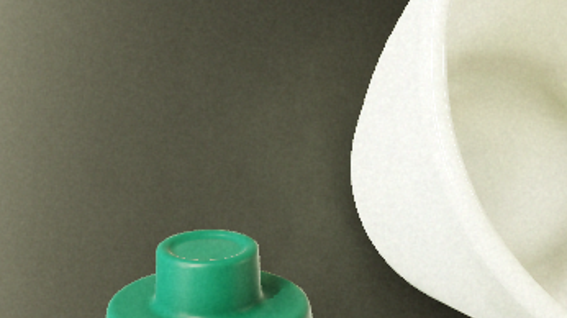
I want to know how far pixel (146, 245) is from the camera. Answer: 0.227 m
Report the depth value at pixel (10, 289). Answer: 0.222 m
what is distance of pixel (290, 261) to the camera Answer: 0.230 m
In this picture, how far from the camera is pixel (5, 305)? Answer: 0.221 m
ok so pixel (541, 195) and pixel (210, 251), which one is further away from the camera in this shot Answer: pixel (541, 195)
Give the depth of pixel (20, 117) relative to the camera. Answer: 0.227 m
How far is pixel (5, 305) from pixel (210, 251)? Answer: 0.139 m
